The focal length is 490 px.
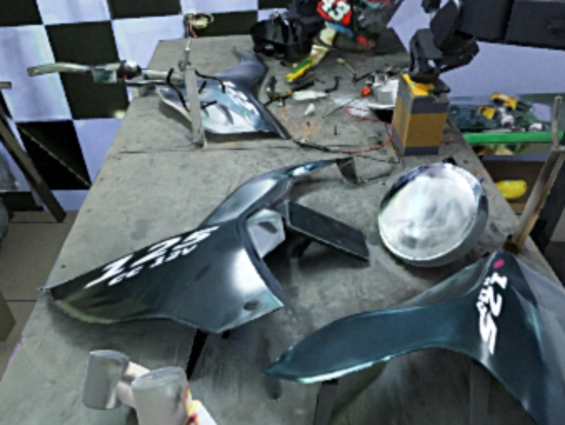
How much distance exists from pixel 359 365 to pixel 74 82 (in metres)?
2.02

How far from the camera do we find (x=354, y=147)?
110.1cm

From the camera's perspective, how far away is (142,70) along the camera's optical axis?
4.365 ft

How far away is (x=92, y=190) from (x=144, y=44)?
127.8 cm

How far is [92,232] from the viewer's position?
86.7 cm

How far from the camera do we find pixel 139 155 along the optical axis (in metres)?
1.08

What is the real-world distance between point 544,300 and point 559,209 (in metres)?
0.93

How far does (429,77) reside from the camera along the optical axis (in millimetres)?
1002

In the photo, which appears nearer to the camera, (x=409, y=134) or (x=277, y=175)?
(x=277, y=175)

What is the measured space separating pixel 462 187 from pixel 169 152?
61.7 cm

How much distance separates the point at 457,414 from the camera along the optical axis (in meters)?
0.62

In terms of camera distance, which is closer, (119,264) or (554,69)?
(119,264)

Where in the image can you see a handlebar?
(137,85)

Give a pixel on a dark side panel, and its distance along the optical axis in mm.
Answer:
(549, 360), 583 mm

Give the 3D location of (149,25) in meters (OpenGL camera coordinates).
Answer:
(-0.562, 0.784, -1.990)

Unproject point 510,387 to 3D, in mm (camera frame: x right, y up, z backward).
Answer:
(226, -177, -538)

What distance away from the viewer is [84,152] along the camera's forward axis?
234.5cm

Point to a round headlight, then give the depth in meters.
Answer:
[424,234], 0.780 meters

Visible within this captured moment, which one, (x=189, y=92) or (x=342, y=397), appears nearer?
(x=342, y=397)

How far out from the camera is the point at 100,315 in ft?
2.14
